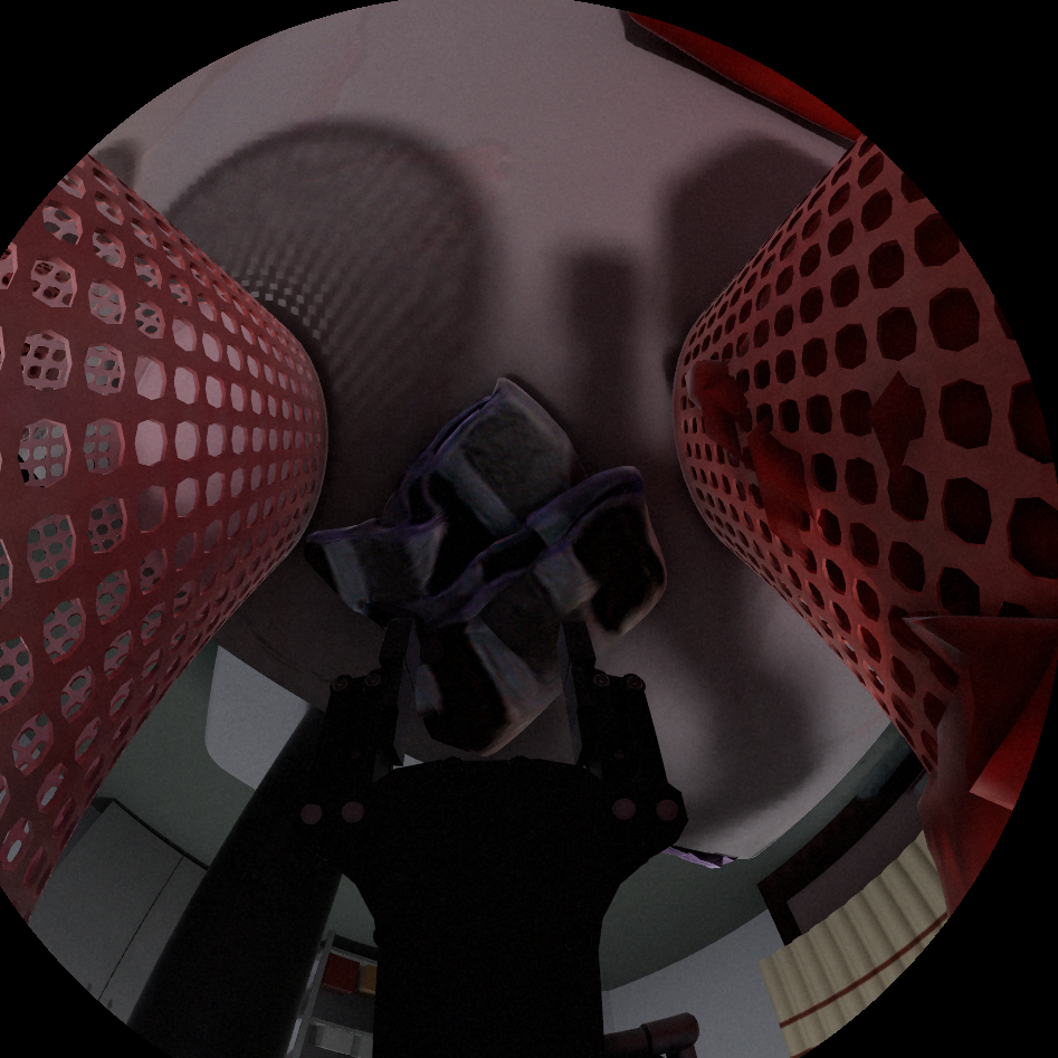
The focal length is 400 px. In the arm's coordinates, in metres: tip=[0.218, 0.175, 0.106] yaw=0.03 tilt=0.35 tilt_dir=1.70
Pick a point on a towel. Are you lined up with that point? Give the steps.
Towel: at (546, 553)
Going straight down, the gripper lands at: (492, 578)
Offset right in the image ≈ 0.025 m
Offset up in the image ≈ 0.015 m
Image right, in the arm's axes = (cos(yaw), sin(yaw)) = (cos(0.03), sin(0.03)) = (1.000, 0.030)
Image up, in the arm's axes = (-sin(yaw), cos(yaw)) = (-0.030, 1.000)
Move = offset right × image right + offset up × image up = 0.025 × (1.000, 0.030) + 0.015 × (-0.030, 1.000) = (0.025, 0.016) m
New position = tip + move = (0.218, 0.175) + (0.025, 0.016) = (0.243, 0.191) m
Length of the move = √(0.025² + 0.016²) = 0.030 m
Lined up (within 0.02 m)? 0.030 ≥ 0.02, so no
